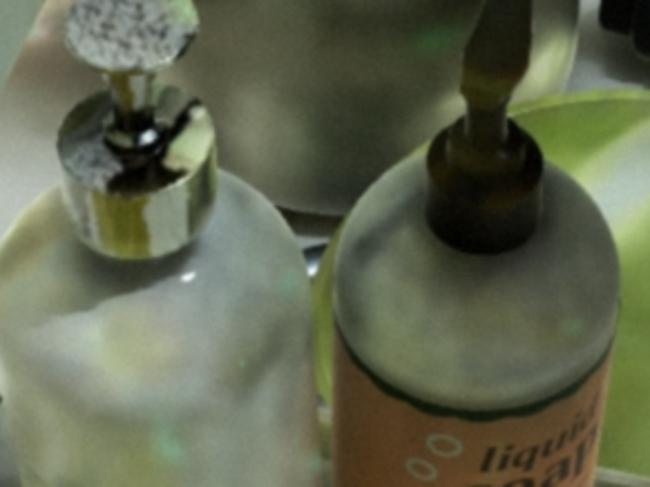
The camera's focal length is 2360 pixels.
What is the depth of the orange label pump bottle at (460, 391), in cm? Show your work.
Real size: about 6.5 cm
Edge pixels: (331, 384), (604, 400)
Size in the image = sqrt((604 - 331)^2 + (400 - 384)^2) = 273 px
Distance from the camera = focal length * real size / size in the image = 2360 * 6.5 / 273 = 56.2 cm
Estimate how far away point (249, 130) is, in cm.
88.6
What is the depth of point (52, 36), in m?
0.98
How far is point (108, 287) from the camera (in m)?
0.50
